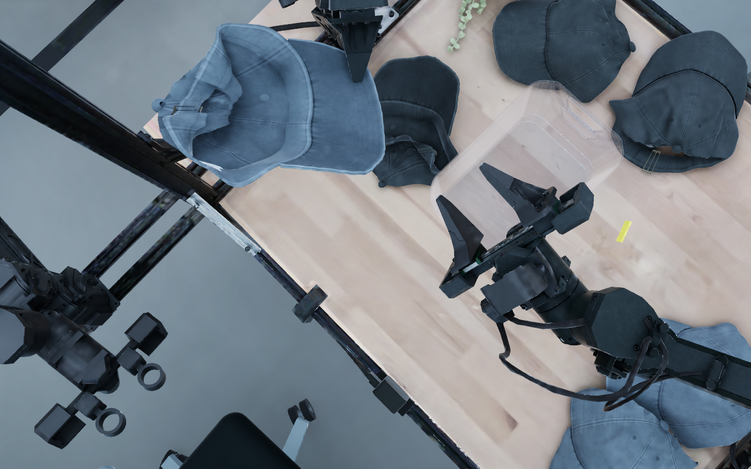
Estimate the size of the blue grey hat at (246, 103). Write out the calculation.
True span ~ 23.7 cm
Endpoints: (158, 112), (377, 90)
Apparent span = sqrt((377 - 158)**2 + (112 - 90)**2) = 220 px
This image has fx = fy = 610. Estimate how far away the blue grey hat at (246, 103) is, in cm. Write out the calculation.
Depth = focal length * true span / apparent span = 610 * 23.7 / 220 = 65.7 cm
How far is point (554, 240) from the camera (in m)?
0.970
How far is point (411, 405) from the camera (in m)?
0.942
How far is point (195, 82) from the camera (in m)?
0.646
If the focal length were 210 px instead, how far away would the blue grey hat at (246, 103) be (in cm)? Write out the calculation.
Depth = focal length * true span / apparent span = 210 * 23.7 / 220 = 22.6 cm
